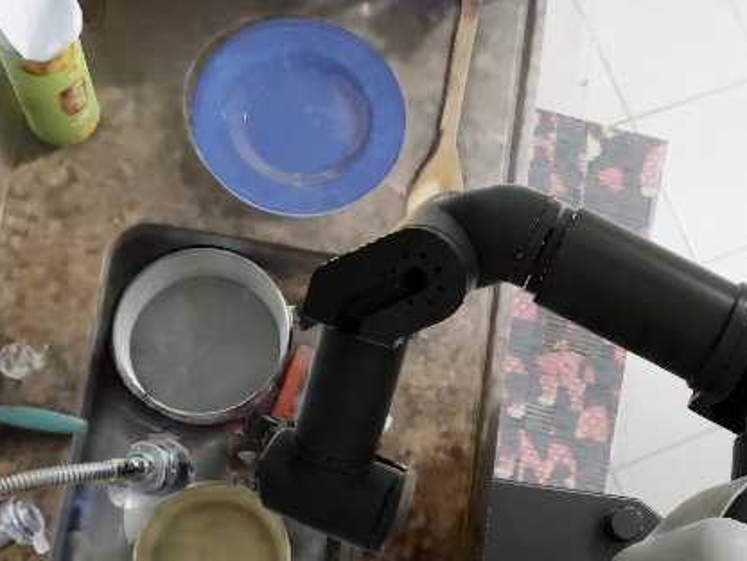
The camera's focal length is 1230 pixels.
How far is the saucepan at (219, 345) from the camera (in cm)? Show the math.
True size: about 19.6 cm
Edges: (127, 280), (274, 383)
Size in pixels = sqrt((274 - 127)^2 + (383 - 280)^2) = 179 px
Distance = focal length * true size / size in pixels = 1230 * 19.6 / 179 = 134.7 cm
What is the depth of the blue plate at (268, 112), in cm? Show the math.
True size: about 23.1 cm
Edges: (192, 116), (405, 116)
Size in pixels = 405 - 192 = 213 px
Distance = focal length * true size / size in pixels = 1230 * 23.1 / 213 = 133.4 cm
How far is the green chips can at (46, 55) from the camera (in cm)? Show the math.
True size: about 7.7 cm
Edges: (7, 74), (79, 41)
Size in pixels = sqrt((79 - 7)^2 + (74 - 41)^2) = 79 px
Distance = focal length * true size / size in pixels = 1230 * 7.7 / 79 = 119.9 cm
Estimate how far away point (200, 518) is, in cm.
139.6
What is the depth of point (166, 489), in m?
1.048
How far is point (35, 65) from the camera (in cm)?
114.7
